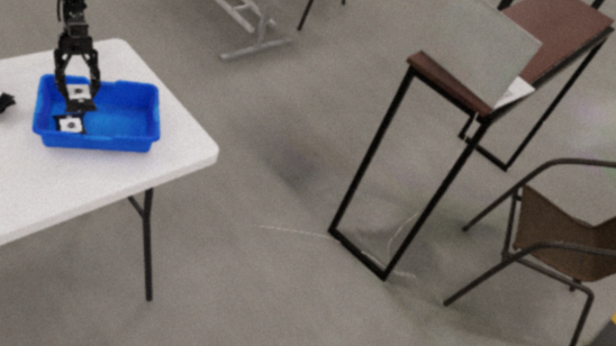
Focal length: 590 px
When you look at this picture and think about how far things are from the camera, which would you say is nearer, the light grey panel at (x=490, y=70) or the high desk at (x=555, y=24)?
The light grey panel
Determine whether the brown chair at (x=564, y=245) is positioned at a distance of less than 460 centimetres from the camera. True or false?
True
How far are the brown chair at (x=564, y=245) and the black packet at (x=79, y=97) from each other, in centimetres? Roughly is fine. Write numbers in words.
One hundred sixty-five centimetres
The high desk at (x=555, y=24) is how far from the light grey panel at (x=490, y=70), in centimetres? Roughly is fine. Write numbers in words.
Eighty-two centimetres
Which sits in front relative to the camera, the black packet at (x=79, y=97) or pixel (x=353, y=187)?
The black packet at (x=79, y=97)
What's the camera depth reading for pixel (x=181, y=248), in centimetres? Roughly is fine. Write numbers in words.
Two hundred thirty-three centimetres
